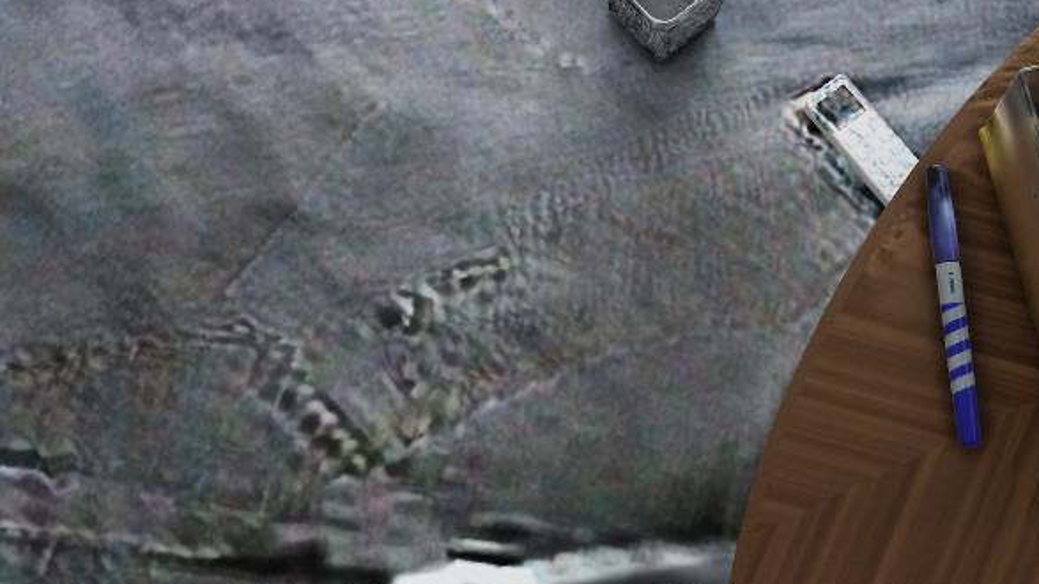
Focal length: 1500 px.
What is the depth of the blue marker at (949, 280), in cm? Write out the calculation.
Real size ~ 13.6 cm
Endpoints: (934, 166), (971, 445)
Size in the image = sqrt((971 - 934)**2 + (445 - 166)**2) = 281 px
Distance from the camera = focal length * real size / size in the image = 1500 * 13.6 / 281 = 72.6 cm
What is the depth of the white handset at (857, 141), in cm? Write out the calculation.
Real size ~ 4.6 cm
Endpoints: (842, 155), (883, 120)
Size in the image = sqrt((883 - 842)**2 + (155 - 120)**2) = 54 px
Distance from the camera = focal length * real size / size in the image = 1500 * 4.6 / 54 = 127.8 cm
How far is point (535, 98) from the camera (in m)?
1.263
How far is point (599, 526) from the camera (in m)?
1.182
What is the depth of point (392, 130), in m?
1.251
